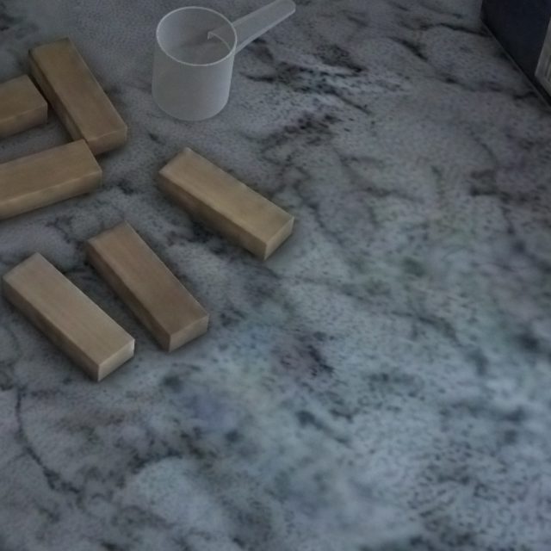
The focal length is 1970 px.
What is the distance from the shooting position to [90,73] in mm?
1108

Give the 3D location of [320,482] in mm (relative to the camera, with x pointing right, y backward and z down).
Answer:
(23, -982, 103)

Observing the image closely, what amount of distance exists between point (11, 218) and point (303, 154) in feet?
0.557

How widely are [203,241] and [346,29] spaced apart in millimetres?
186

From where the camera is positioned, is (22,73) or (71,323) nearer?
(71,323)

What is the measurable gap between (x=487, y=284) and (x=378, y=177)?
91 millimetres

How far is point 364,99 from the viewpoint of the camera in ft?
3.742

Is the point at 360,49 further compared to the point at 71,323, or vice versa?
the point at 360,49

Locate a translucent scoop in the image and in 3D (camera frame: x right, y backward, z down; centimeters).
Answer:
(198,72), at (-4.2, -108.0, -11.1)

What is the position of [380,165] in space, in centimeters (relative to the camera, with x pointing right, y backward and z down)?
(6.0, -111.1, -6.2)

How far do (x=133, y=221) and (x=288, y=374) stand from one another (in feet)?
0.414

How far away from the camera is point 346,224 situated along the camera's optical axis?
3.554ft

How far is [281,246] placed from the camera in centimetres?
106.9

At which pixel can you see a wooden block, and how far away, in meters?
(87, 332), 1.002 meters

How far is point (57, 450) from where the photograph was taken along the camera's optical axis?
97.6 centimetres

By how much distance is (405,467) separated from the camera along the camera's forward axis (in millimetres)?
992

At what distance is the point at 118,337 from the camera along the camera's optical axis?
3.288ft

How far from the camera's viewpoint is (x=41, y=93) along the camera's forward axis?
3.661 feet
